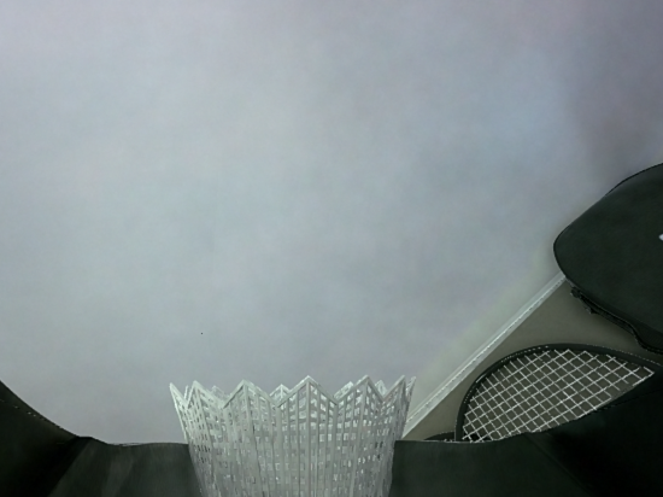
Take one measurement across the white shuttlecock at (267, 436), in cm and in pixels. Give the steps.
True span: about 5.1 cm
Edge pixels: (184, 436), (402, 436)
Span in pixels = 402 - 184 = 218 px
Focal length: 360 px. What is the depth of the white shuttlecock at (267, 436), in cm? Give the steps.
Distance from the camera = focal length * true span / span in pixels = 360 * 5.1 / 218 = 8.4 cm
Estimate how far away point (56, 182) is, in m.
0.360
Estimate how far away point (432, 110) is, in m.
0.394
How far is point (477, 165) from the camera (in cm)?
41.4
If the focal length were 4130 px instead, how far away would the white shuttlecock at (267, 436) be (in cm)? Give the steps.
Distance from the camera = focal length * true span / span in pixels = 4130 * 5.1 / 218 = 96.6 cm
